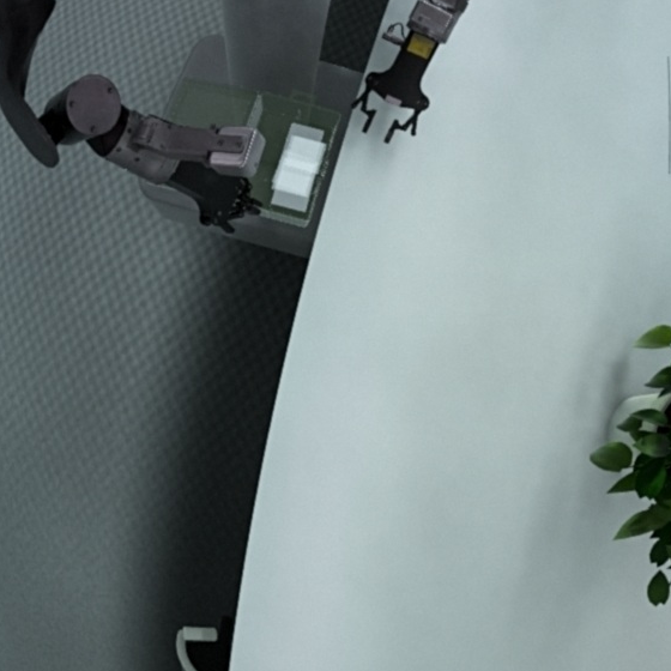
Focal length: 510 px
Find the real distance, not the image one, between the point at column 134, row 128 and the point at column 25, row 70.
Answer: 12.9 cm
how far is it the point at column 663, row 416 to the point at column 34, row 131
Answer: 71.9 cm
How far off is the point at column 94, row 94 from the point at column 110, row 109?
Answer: 2.3 cm
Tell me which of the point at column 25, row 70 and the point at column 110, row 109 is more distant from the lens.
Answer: the point at column 110, row 109
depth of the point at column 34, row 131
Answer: 37.6 cm
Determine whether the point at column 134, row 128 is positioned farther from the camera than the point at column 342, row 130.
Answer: nope
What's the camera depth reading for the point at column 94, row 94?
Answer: 39.4 cm
